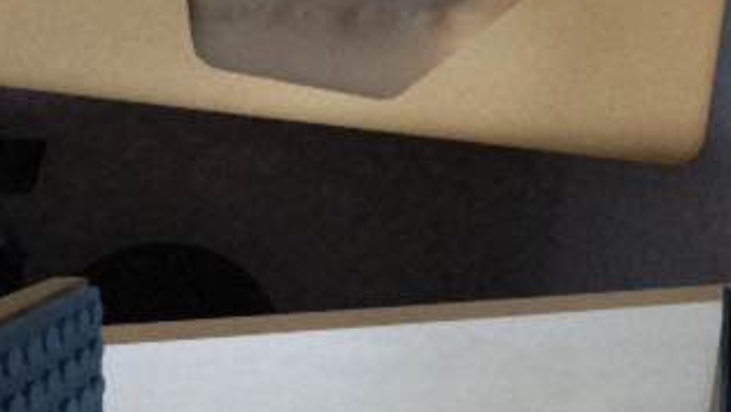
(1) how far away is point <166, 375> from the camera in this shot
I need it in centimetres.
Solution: 29.1 centimetres
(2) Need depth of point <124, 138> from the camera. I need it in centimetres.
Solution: 97.7 centimetres
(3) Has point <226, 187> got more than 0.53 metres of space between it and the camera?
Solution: yes
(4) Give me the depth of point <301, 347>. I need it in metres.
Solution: 0.298 metres
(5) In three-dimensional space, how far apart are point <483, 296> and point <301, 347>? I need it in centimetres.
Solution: 80.7 centimetres
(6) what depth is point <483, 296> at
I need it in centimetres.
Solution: 107.9 centimetres
